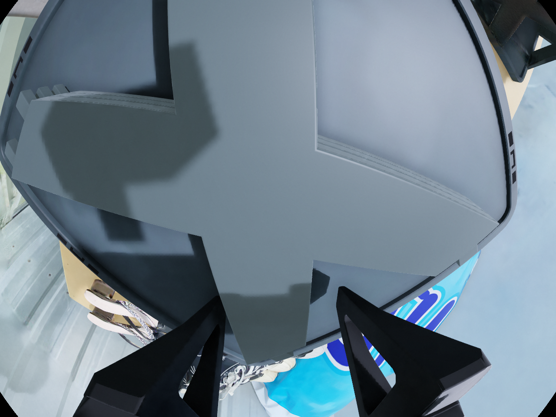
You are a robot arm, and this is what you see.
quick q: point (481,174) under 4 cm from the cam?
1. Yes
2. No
2
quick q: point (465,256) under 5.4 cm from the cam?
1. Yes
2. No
2
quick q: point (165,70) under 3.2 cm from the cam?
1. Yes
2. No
2
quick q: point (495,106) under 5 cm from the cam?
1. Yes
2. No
2
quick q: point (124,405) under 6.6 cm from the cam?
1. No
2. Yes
2
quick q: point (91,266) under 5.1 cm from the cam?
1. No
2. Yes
1
